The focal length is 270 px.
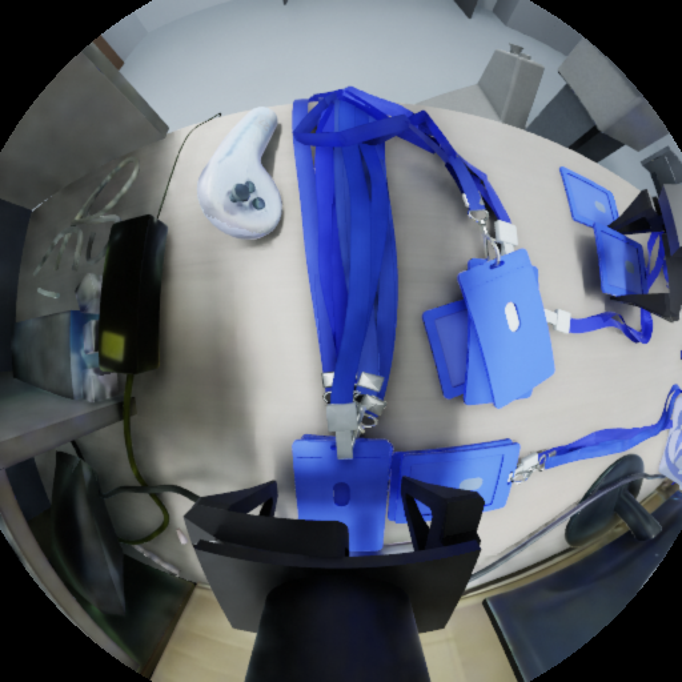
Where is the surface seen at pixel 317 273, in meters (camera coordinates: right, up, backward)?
(-0.017, 0.048, -0.186)

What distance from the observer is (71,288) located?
0.640 ft

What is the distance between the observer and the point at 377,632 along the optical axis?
0.139 feet

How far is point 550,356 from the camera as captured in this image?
0.578 ft

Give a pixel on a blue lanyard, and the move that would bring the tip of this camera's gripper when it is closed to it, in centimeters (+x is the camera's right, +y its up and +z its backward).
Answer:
(453, 165), offset (8.6, 23.4, 0.9)

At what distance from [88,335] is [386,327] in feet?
0.830

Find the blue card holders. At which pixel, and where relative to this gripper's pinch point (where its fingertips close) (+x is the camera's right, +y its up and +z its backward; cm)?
[472, 388], offset (10.0, 6.7, -1.5)

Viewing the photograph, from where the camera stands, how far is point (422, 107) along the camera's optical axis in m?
0.185

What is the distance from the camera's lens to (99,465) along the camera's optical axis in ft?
0.659

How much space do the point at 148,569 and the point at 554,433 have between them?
1.691 ft

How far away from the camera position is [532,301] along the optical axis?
0.555 feet

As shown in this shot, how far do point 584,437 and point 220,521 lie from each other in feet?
1.076

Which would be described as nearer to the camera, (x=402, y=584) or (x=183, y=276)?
(x=402, y=584)

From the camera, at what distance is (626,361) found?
189mm

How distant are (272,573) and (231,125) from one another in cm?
32.6

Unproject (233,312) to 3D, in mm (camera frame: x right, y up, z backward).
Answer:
(-82, 22, -193)

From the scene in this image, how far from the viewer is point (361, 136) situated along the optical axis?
15.7 centimetres

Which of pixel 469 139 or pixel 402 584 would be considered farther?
pixel 469 139

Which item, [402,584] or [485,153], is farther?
[485,153]
